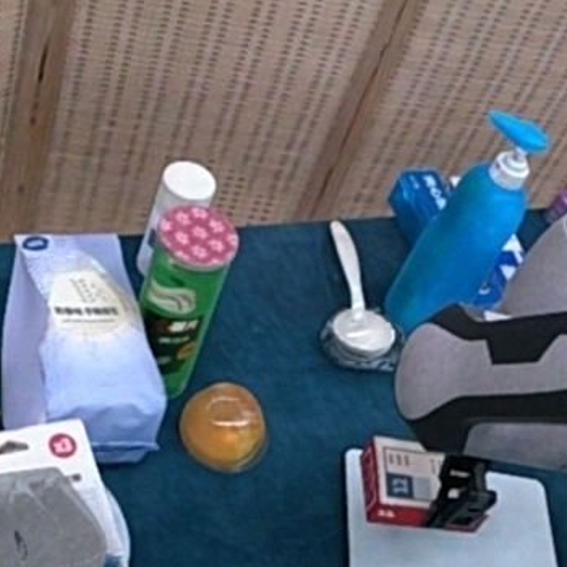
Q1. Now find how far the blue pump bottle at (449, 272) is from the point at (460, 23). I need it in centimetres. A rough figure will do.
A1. 70 cm

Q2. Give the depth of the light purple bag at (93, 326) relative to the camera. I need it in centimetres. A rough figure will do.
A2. 100 cm

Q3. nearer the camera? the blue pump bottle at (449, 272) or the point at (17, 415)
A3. the point at (17, 415)

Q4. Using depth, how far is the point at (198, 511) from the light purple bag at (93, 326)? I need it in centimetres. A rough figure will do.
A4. 20 cm

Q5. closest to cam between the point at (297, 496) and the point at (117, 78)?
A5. the point at (297, 496)

